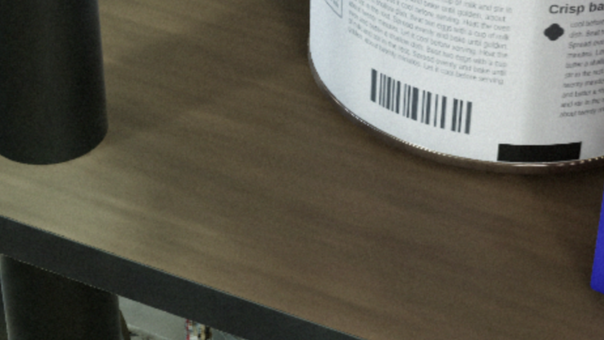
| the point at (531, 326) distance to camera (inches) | 14.4 |
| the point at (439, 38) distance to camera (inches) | 15.3 |
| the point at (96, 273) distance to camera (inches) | 15.3 |
